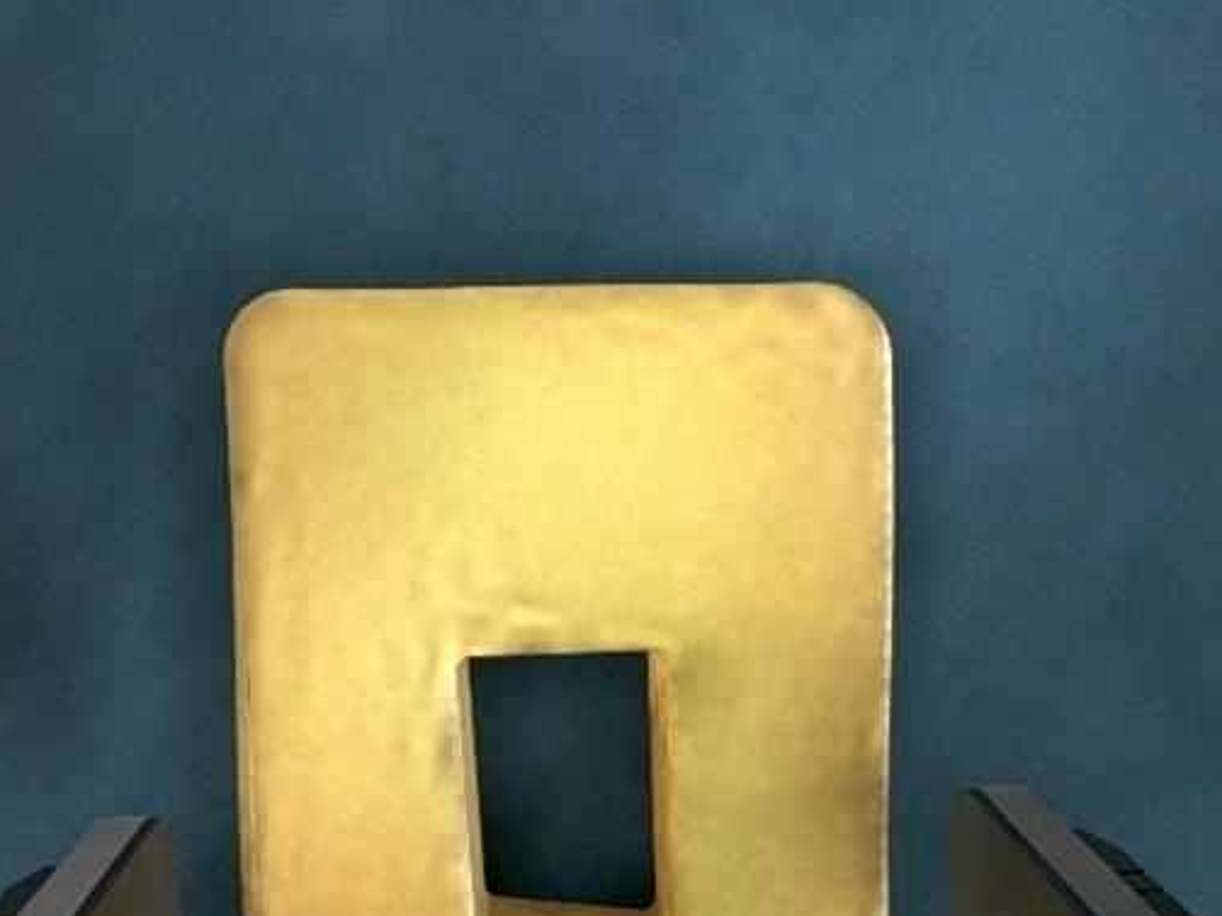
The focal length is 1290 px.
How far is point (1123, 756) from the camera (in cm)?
16.8
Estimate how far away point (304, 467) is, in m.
0.137
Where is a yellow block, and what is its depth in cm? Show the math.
Pixel: (574, 509)
Opposite edges: (238, 754), (889, 733)
Size in pixels = √((889 − 238)² + (754 − 733)²) = 651 px
True size ≈ 7.1 cm
Depth = focal length × true size / size in pixels = 1290 × 7.1 / 651 = 14.1 cm
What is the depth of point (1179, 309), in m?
0.163
